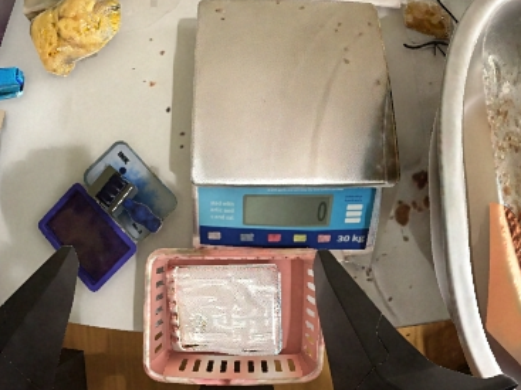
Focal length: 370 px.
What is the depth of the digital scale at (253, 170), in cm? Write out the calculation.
Actual size ~ 19.3 cm
Edges: (191, 126), (397, 134)
Apparent size = sqrt((397 - 191)**2 + (134 - 126)**2) = 206 px
Depth = focal length * actual size / apparent size = 370 * 19.3 / 206 = 34.7 cm
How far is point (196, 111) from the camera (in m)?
0.34
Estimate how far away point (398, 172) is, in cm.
31.3
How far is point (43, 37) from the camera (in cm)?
40.6
